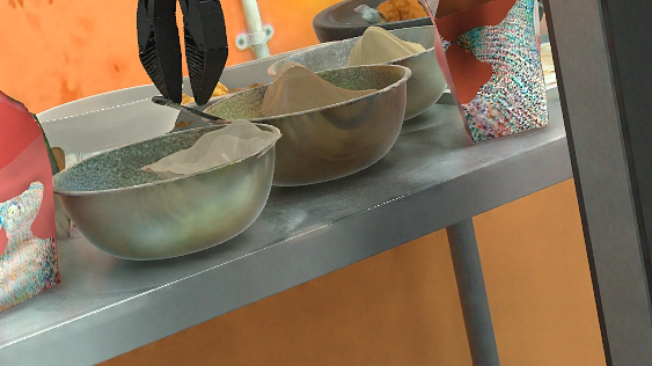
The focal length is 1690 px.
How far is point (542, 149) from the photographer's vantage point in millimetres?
1491

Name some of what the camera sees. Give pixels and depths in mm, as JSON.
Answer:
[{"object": "steel mixing bowl", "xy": [171, 227], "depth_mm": 1323}, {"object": "black long handled spoon", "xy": [166, 102], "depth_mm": 1457}]

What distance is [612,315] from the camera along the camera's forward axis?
3.714ft

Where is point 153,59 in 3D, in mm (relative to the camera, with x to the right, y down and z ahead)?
(-151, -108, 1479)

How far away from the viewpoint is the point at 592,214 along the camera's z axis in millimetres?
1119

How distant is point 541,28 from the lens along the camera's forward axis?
2.082 m

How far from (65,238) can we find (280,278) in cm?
25.4

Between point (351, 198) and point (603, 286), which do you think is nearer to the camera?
point (603, 286)

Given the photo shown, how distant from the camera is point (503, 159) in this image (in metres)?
1.469

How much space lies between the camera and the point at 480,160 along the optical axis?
147.9cm

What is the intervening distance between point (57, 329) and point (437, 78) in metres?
0.566

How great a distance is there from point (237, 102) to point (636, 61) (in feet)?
2.076

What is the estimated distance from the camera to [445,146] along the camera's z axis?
1.560m

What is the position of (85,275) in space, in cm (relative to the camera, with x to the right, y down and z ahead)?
(-19.6, 7.5, 137.6)

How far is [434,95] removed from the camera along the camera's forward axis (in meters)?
1.689

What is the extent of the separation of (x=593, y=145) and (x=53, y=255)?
1.570ft

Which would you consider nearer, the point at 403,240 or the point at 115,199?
the point at 115,199
